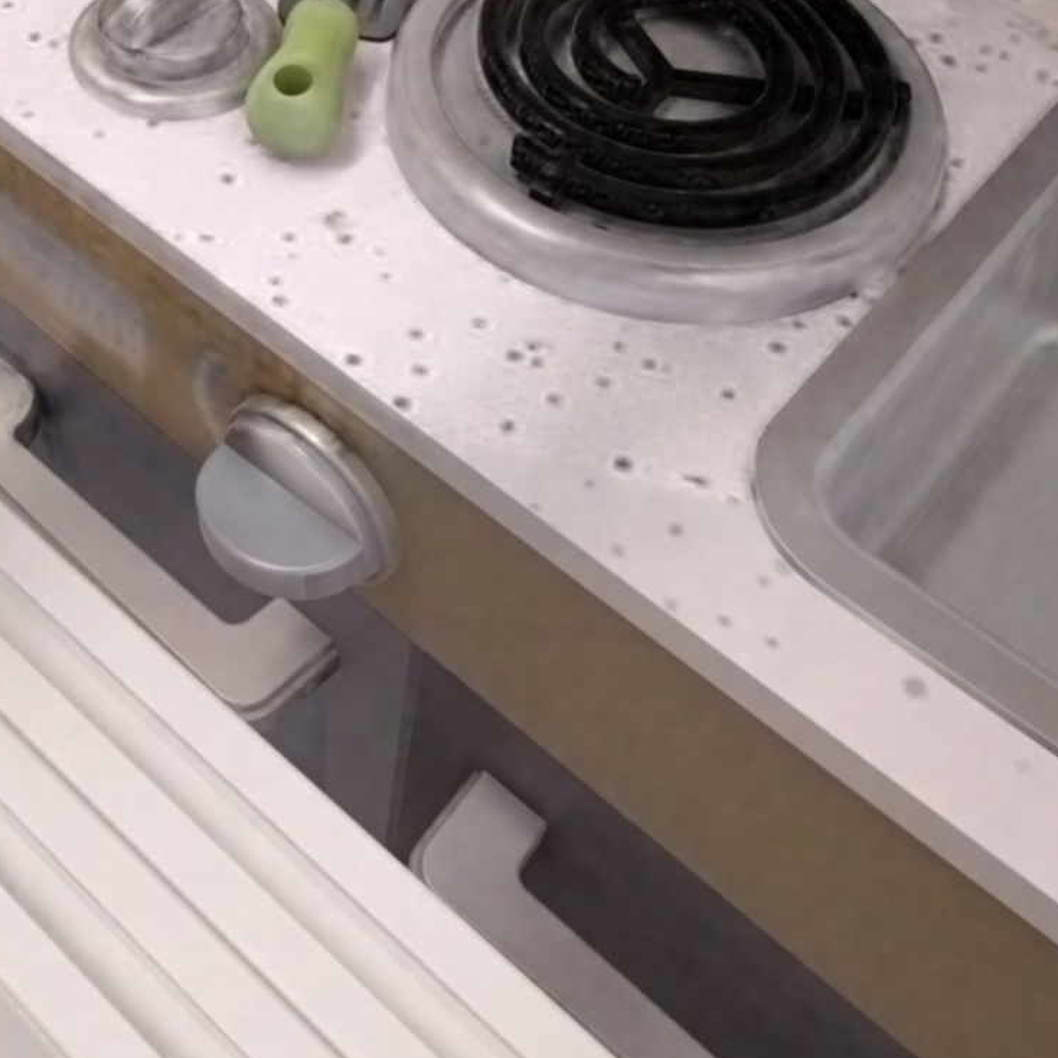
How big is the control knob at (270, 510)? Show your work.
Actual span: about 4.8 cm
Edge pixels: (212, 452), (348, 588)
Span in the image = sqrt((348 - 212)^2 + (588 - 452)^2) = 192 px
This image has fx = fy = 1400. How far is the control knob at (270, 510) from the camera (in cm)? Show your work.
Distance = focal length * actual span / span in the image = 1400 * 4.8 / 192 = 35.0 cm
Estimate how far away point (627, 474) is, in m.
0.279
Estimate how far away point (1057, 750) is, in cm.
24.4
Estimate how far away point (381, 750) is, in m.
0.426
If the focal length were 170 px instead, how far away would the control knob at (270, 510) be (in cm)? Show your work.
Distance = focal length * actual span / span in the image = 170 * 4.8 / 192 = 4.2 cm
